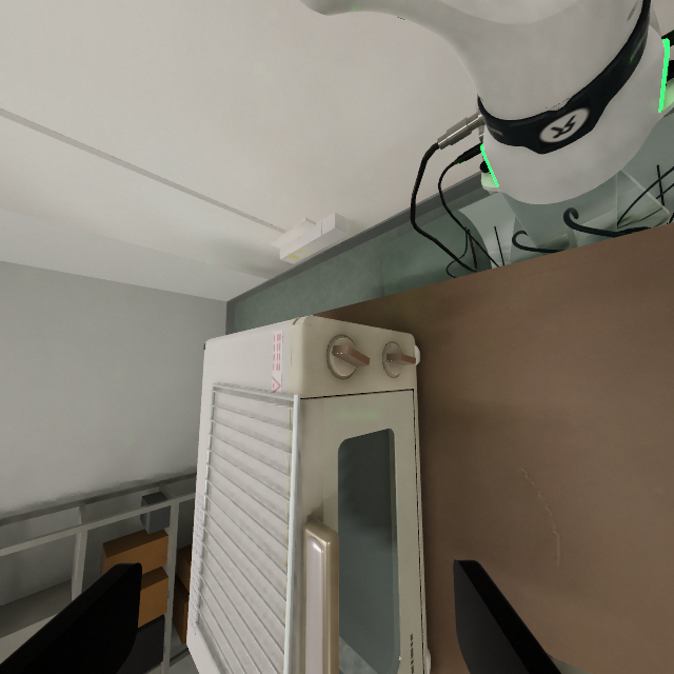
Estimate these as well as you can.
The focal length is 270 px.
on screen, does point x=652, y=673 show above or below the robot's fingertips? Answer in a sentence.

Point x=652, y=673 appears below the robot's fingertips in the shot.

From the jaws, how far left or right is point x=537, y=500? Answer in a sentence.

It comes to 0.192 metres right.

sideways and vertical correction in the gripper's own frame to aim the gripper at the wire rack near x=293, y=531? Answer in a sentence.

Move 0.021 metres left and 0.054 metres down.

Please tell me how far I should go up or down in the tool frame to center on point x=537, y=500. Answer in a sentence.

Move the gripper 0.057 metres down.

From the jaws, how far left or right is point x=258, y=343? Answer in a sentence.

It comes to 0.065 metres left.

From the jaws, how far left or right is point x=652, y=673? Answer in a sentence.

It comes to 0.233 metres right.

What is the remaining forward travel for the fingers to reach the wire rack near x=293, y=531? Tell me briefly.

Approximately 0.115 metres.

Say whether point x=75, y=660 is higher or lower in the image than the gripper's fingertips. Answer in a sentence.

In the image, point x=75, y=660 appears lower than the gripper's fingertips.

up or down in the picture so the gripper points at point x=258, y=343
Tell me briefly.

Up, in the camera frame.

